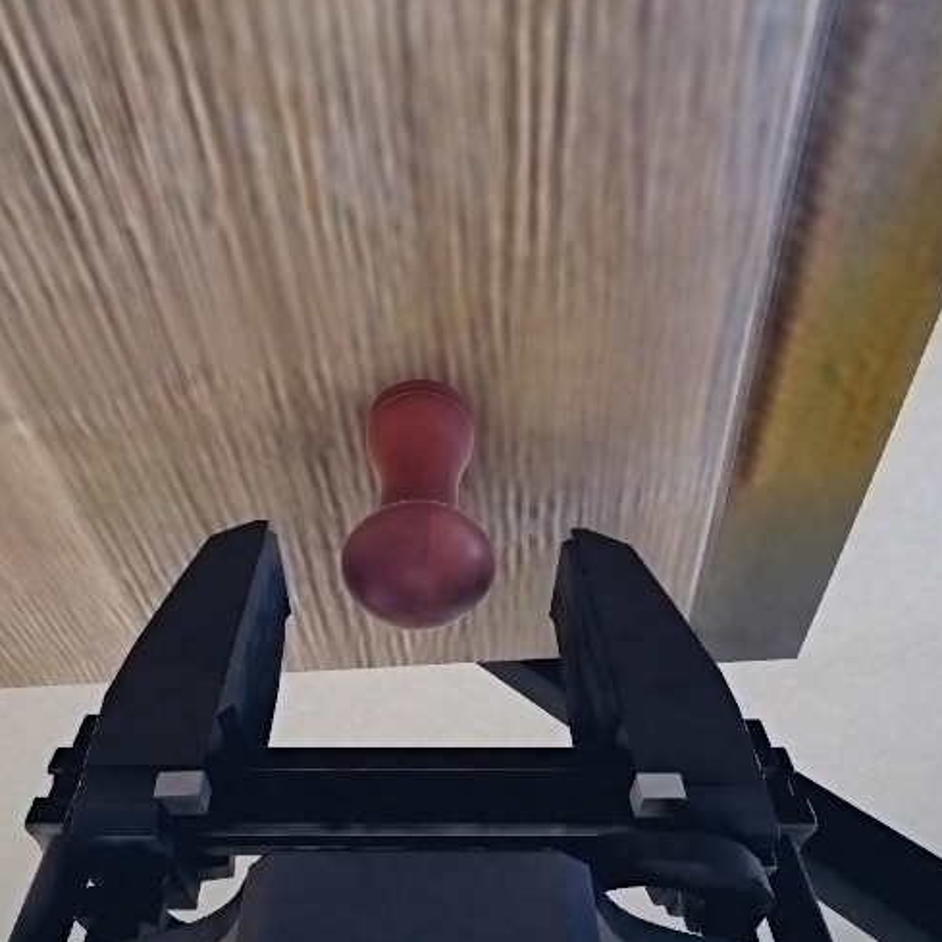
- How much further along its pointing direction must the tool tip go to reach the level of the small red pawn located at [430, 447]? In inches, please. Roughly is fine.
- 1 in
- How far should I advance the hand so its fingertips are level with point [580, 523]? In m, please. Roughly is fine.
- 0.05 m
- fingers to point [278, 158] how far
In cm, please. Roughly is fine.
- 8 cm
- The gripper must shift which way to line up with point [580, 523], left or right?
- right
